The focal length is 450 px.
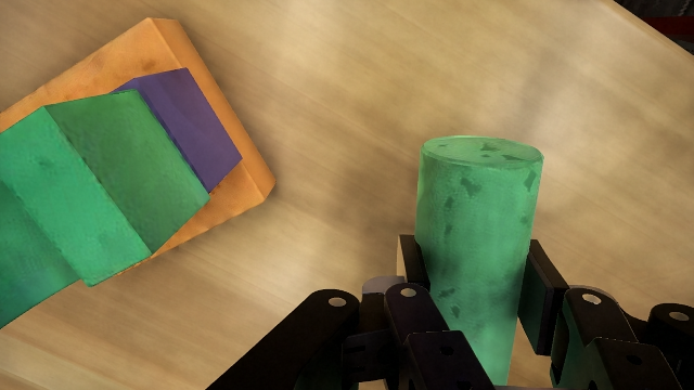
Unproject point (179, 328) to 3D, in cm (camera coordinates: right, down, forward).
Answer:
(-8.1, 6.5, 21.9)

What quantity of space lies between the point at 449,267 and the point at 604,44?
0.11 meters

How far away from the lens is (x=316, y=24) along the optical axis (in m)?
0.17

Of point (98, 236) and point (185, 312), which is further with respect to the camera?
point (185, 312)

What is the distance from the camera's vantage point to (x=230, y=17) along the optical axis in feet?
0.56

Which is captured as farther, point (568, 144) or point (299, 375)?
point (568, 144)

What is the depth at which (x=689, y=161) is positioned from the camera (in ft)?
0.60

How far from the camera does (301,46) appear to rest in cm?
17.4

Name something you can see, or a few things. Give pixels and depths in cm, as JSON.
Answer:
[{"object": "purple block", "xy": [195, 119], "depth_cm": 14.2}, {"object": "green block", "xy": [71, 167], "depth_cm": 9.1}]

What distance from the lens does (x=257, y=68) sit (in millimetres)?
177

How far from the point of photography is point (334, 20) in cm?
17.1

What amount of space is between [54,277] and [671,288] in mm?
240

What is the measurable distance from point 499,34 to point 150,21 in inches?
4.91

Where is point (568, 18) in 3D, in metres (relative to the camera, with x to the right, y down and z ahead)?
(0.082, -0.065, 0.168)

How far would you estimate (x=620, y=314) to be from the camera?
0.11 m

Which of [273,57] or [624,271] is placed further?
[624,271]

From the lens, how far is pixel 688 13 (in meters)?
1.06

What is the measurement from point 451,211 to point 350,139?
67 mm
